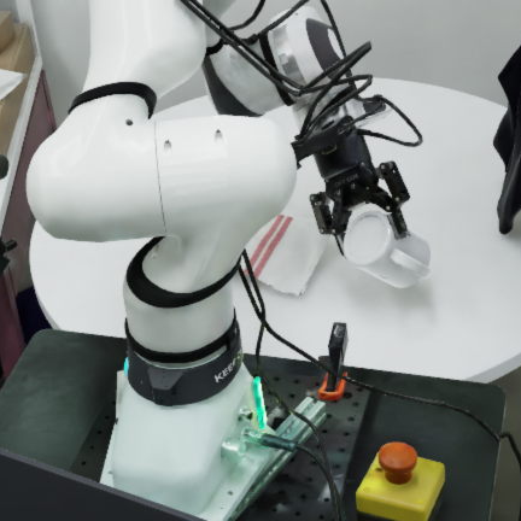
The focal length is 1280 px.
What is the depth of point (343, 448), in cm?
141.9
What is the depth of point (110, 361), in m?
1.591
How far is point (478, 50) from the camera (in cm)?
263.6
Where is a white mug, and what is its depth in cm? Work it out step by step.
Pixel: (387, 257)
Endpoints: (347, 228), (430, 272)
Size in the image = √((430 - 347)² + (272 - 228)²) = 94 px
True size ≈ 13.2 cm
Depth = focal length · true size / size in the image = 1280 · 13.2 / 94 = 179.7 cm
